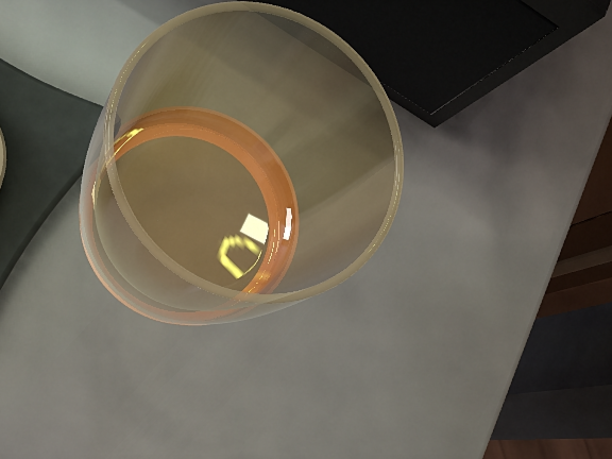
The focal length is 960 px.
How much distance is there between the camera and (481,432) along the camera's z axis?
12.34 inches

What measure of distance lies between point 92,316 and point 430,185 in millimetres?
121

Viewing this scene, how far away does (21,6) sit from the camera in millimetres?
290

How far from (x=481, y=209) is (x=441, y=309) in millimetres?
39

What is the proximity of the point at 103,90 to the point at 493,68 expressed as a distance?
11.8cm

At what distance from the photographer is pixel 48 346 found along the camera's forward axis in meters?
0.272

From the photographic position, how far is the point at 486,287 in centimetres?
32.5

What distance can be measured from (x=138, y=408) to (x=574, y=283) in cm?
91.4

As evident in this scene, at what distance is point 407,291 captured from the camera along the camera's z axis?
12.40 inches

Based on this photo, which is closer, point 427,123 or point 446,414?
point 446,414

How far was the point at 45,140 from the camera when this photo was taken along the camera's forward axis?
271 mm

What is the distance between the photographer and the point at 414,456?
0.997 feet

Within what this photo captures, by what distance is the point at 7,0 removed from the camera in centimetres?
28.9

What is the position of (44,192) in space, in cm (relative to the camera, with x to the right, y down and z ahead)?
(-7.3, -1.0, 26.8)

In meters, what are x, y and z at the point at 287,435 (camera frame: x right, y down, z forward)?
(-0.006, 0.062, 0.291)

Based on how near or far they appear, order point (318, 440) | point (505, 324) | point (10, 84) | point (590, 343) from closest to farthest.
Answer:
point (10, 84) < point (318, 440) < point (505, 324) < point (590, 343)

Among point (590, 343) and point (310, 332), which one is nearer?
point (310, 332)

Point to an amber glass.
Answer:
(243, 177)
